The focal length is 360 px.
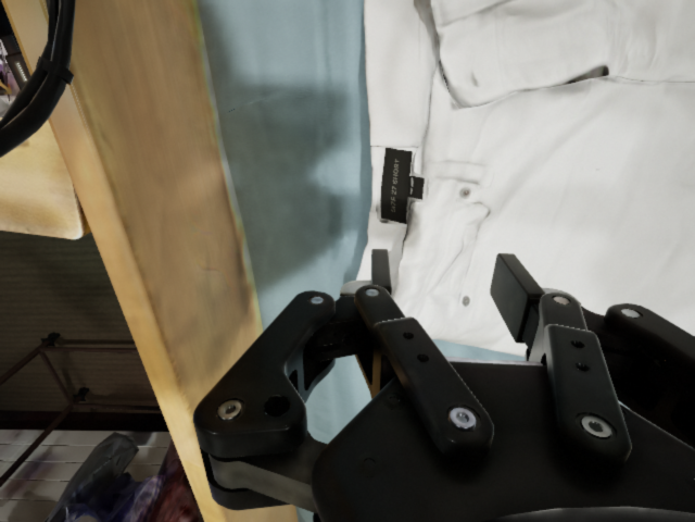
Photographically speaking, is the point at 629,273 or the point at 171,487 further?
the point at 171,487

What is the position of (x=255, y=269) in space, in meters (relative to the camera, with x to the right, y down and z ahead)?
(-0.091, 0.008, 0.359)

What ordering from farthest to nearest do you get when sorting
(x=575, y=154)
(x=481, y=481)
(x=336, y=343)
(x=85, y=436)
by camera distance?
1. (x=85, y=436)
2. (x=575, y=154)
3. (x=336, y=343)
4. (x=481, y=481)

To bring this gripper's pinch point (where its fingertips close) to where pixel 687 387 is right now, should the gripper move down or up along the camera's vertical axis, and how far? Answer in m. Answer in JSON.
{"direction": "down", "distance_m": 0.030}

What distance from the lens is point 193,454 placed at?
249 millimetres

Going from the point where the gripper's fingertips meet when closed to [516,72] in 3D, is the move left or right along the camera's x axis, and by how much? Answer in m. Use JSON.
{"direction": "right", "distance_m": 0.075}

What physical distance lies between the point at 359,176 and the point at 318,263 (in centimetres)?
9.3

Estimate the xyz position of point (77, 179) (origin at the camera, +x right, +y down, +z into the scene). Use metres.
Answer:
(-0.122, -0.037, 0.164)

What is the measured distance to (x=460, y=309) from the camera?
33.8 centimetres

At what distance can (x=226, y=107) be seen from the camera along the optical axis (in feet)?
0.886

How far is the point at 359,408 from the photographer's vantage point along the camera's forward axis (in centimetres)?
44.4

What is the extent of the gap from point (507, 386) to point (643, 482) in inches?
1.11

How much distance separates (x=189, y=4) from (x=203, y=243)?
0.170 metres

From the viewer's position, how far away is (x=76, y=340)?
5.071 ft

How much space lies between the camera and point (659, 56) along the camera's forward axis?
27.1 cm

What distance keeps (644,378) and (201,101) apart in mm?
302

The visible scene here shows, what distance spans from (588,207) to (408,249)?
164 millimetres

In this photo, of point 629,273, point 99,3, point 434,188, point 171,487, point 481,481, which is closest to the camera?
point 481,481

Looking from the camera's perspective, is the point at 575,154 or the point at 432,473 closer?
the point at 432,473

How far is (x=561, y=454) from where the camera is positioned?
7.2cm

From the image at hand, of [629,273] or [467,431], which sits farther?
[629,273]

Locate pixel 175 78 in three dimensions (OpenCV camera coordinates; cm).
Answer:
(-11.1, -11.7, 23.2)

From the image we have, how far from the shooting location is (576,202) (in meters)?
0.310

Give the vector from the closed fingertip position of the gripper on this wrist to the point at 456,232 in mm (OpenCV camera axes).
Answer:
(47, -27, 127)

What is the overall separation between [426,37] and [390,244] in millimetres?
156

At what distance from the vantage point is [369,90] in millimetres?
269

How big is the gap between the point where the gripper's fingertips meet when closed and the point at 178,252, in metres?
0.159
